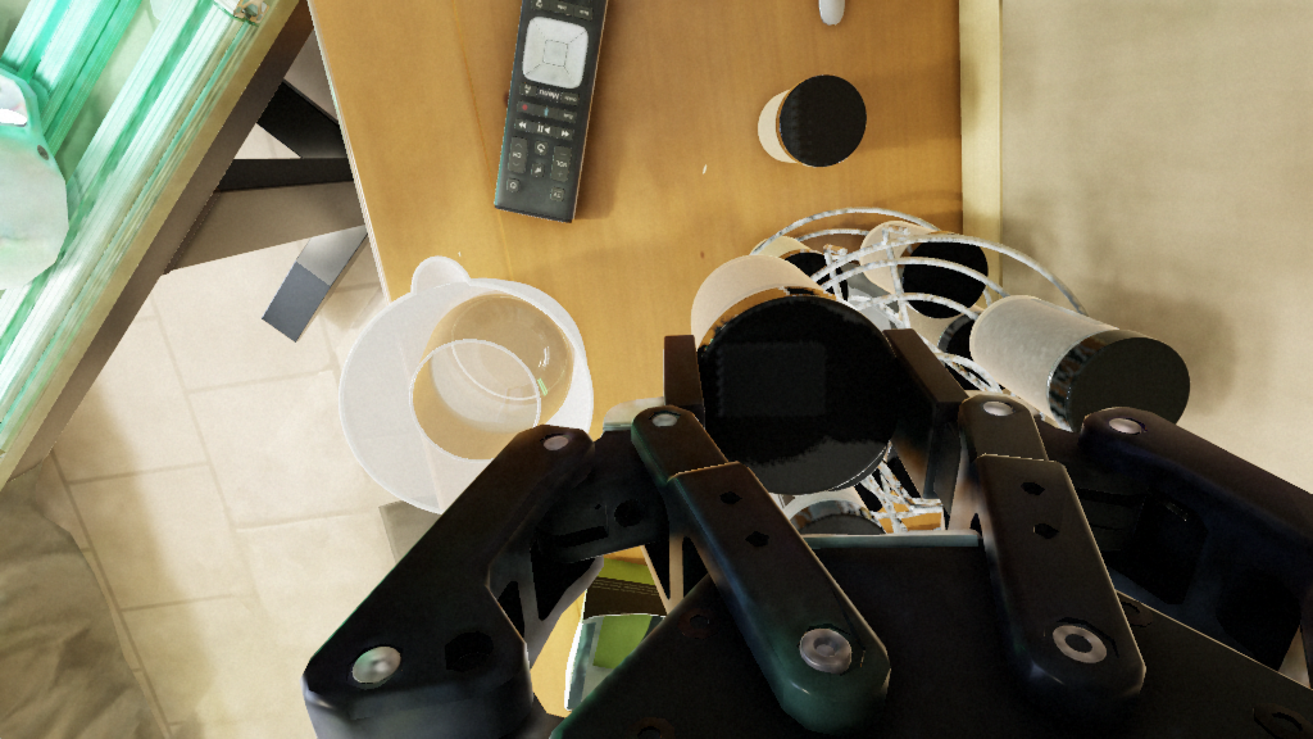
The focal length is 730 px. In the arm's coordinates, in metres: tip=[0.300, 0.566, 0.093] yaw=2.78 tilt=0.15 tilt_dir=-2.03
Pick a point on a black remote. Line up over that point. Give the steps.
Black remote: pixel (555, 137)
Going straight down, the gripper lands at: (746, 308)
Offset right in the image ~ -0.086 m
Offset up in the image ~ 0.060 m
Image right, in the arm's axes = (cos(yaw), sin(yaw)) = (cos(2.78), sin(2.78)) = (-0.935, 0.354)
Image up, in the arm's axes = (-sin(yaw), cos(yaw)) = (-0.354, -0.935)
Move = offset right * image right + offset up * image up = -0.086 * (-0.935, 0.354) + 0.060 * (-0.354, -0.935) = (0.059, -0.087) m
Target = tip + move = (0.300, 0.566) + (0.059, -0.087) = (0.359, 0.479) m
Length of the move = sqrt(0.059**2 + (-0.087)**2) = 0.105 m
Already lined up (within 0.02 m)? 0.105 >= 0.02, so no
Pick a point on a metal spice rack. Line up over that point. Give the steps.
Metal spice rack: pixel (869, 295)
Going straight down, the gripper lands at: (746, 308)
Offset right in the image ~ 0.113 m
Offset up in the image ~ -0.046 m
Image right, in the arm's axes = (cos(yaw), sin(yaw)) = (cos(2.78), sin(2.78)) = (-0.935, 0.354)
Image up, in the arm's axes = (-sin(yaw), cos(yaw)) = (-0.354, -0.935)
Move = offset right * image right + offset up * image up = 0.113 * (-0.935, 0.354) + (-0.046) * (-0.354, -0.935) = (-0.089, 0.083) m
Target = tip + move = (0.300, 0.566) + (-0.089, 0.083) = (0.211, 0.649) m
Length of the move = sqrt((-0.089)**2 + 0.083**2) = 0.122 m
Already lined up (within 0.02 m)? 0.122 >= 0.02, so no
